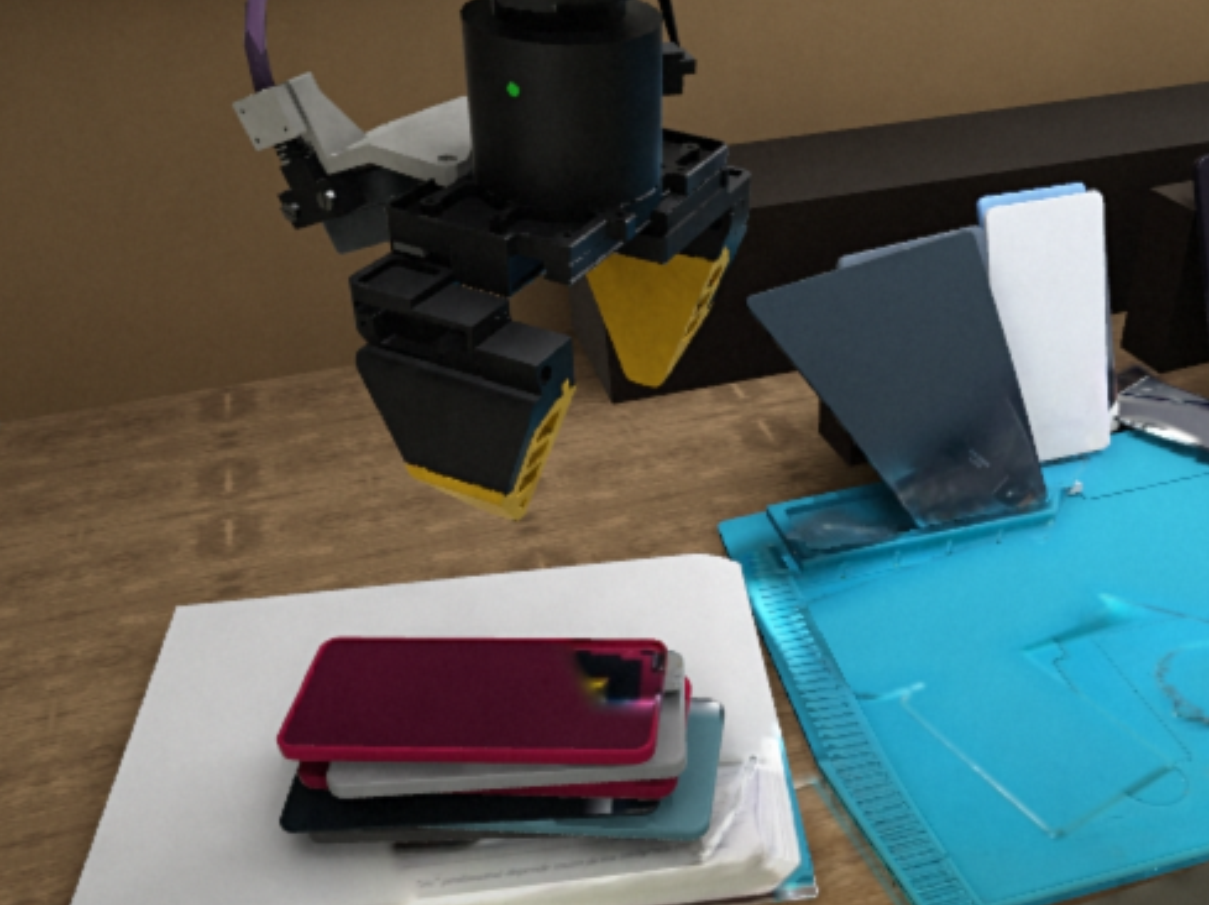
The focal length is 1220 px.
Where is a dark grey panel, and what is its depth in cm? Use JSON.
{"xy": [933, 349], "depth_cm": 66.9}
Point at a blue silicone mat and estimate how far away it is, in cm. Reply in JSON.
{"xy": [1096, 693], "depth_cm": 57.3}
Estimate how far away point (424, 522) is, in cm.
70.6
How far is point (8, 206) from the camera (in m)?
0.737
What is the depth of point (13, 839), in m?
0.524
